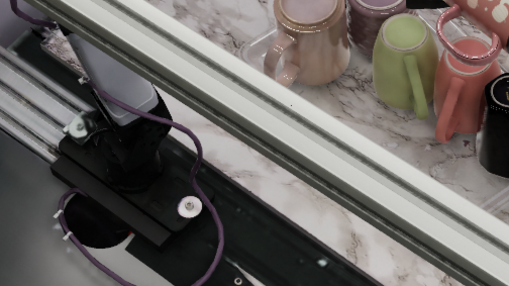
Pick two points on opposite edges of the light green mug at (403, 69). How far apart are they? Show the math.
Actual size ~ 12.1 cm
Endpoints: (397, 108), (412, 14)
Size in the image = sqrt((412 - 397)**2 + (108 - 14)**2) = 95 px
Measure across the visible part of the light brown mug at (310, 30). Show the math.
Actual size ~ 8.5 cm
Endpoints: (276, 33), (347, 28)
Size in the image = sqrt((347 - 276)**2 + (33 - 28)**2) = 71 px
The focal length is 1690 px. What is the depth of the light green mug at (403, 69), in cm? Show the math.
Distance from the camera = focal length * actual size / size in the image = 1690 * 12.1 / 95 = 215.3 cm
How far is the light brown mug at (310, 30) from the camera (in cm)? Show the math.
Distance from the camera = focal length * actual size / size in the image = 1690 * 8.5 / 71 = 202.3 cm
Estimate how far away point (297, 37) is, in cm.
200.5
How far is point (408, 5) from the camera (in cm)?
186.5
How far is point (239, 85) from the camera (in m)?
0.936
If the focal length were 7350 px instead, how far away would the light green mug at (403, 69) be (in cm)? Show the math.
Distance from the camera = focal length * actual size / size in the image = 7350 * 12.1 / 95 = 936.2 cm
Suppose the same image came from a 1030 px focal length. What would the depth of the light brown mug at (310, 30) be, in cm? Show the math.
Distance from the camera = focal length * actual size / size in the image = 1030 * 8.5 / 71 = 123.3 cm
